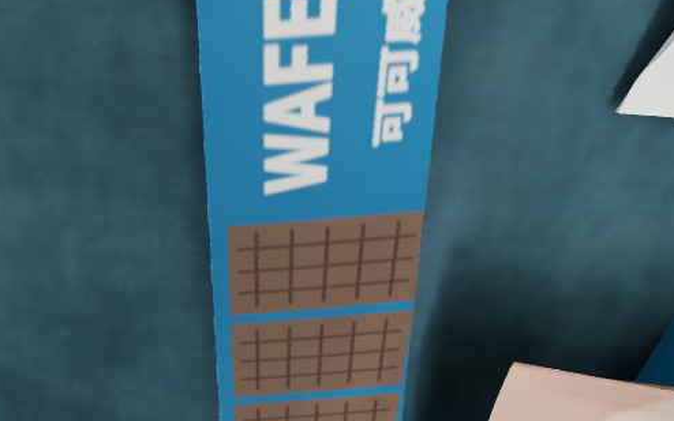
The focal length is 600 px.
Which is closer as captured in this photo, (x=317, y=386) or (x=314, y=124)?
(x=314, y=124)

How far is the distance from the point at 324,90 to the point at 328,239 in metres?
0.04

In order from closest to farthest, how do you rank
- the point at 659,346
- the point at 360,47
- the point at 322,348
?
the point at 360,47 < the point at 322,348 < the point at 659,346

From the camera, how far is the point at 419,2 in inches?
4.52

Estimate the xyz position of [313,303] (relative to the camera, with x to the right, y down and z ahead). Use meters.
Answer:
(-0.006, 0.023, 0.146)

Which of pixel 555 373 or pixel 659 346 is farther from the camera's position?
pixel 659 346

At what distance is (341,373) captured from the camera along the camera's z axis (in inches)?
6.23

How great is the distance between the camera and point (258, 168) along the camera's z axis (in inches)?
4.98

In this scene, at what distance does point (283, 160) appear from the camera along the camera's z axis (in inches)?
4.97

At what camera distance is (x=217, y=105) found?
11.9 centimetres

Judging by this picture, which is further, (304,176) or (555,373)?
(555,373)

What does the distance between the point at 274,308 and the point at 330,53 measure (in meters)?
0.06

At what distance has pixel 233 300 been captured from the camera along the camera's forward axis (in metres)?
0.14

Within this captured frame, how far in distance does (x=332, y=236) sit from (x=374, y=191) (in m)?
0.01

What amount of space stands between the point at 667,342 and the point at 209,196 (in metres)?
0.18

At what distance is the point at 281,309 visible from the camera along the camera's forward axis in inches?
5.74

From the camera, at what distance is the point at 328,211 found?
0.13 m

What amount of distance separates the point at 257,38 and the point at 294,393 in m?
0.09

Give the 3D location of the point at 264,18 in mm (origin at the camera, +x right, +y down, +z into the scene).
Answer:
(-14, -36, 112)

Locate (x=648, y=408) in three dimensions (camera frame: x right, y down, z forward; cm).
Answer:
(8.1, 5.2, 16.4)

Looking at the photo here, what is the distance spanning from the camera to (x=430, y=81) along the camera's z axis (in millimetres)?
123

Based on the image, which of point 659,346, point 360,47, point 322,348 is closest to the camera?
point 360,47

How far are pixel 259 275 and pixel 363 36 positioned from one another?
59mm
